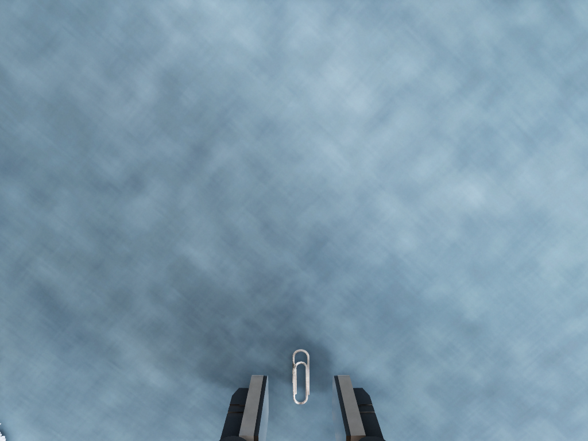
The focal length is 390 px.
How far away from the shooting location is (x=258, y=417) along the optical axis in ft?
0.460

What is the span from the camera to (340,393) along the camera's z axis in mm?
153

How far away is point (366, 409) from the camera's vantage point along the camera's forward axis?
0.150m

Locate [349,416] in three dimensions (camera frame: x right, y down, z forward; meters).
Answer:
(0.020, 0.070, 0.141)

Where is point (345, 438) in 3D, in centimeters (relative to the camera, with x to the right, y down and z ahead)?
(1.8, 7.4, 13.2)

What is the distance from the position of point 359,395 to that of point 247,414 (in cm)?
4.6

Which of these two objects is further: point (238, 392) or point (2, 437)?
point (2, 437)

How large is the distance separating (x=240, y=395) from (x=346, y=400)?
42 millimetres

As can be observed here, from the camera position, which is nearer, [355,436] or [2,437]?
[355,436]

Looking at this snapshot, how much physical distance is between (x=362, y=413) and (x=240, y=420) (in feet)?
0.149

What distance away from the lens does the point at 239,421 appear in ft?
0.471

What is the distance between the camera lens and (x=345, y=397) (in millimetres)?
151

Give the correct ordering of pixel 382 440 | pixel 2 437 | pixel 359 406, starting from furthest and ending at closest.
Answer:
pixel 2 437 > pixel 359 406 > pixel 382 440

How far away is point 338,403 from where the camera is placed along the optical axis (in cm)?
15.0

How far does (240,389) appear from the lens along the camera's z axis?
6.37 inches

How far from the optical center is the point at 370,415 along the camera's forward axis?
0.147 metres
